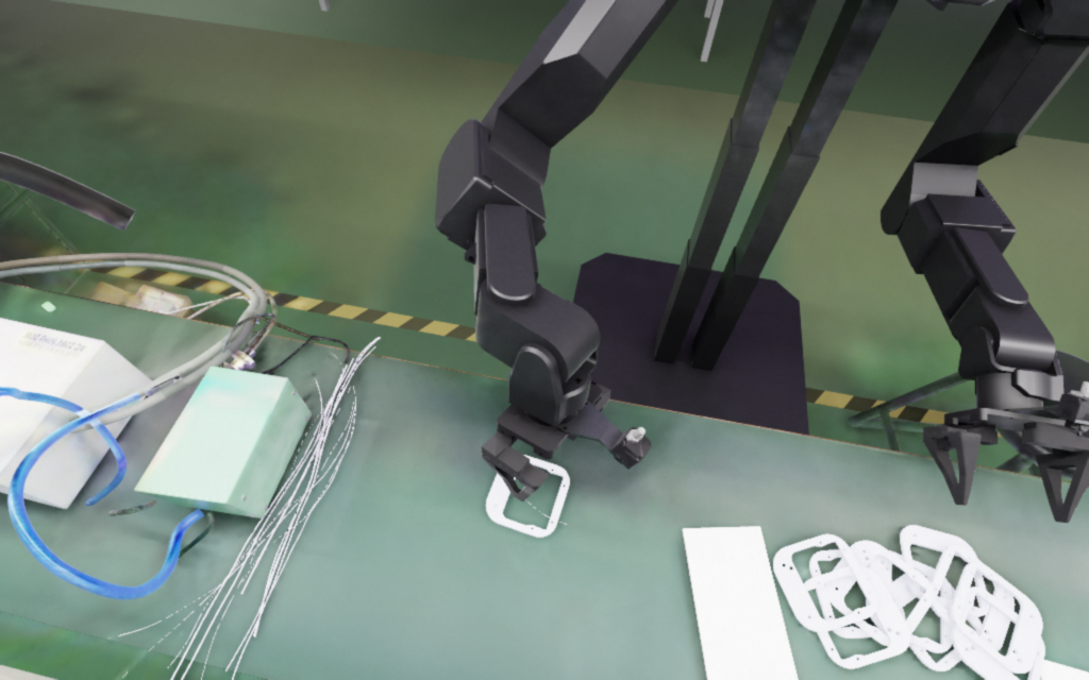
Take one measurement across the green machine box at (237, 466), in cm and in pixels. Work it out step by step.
True size ≈ 12.6 cm
Edges: (172, 427), (275, 489)
Size in pixels = √((275 − 172)² + (489 − 427)²) = 120 px
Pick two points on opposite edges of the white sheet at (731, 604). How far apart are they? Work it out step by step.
True size ≈ 9.2 cm
Edges: (695, 611), (777, 597)
Size in pixels = √((777 − 695)² + (611 − 597)²) = 83 px
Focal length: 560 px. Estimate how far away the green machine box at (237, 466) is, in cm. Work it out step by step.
Depth = focal length × true size ÷ size in pixels = 560 × 12.6 ÷ 120 = 58.8 cm
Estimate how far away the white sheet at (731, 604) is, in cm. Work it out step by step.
Depth = focal length × true size ÷ size in pixels = 560 × 9.2 ÷ 83 = 62.1 cm
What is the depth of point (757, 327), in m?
1.486
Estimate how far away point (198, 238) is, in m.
1.938
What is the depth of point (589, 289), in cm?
154.5
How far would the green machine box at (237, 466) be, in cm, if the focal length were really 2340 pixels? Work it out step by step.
Depth = focal length × true size ÷ size in pixels = 2340 × 12.6 ÷ 120 = 245.7 cm
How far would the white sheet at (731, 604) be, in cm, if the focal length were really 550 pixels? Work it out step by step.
Depth = focal length × true size ÷ size in pixels = 550 × 9.2 ÷ 83 = 61.0 cm
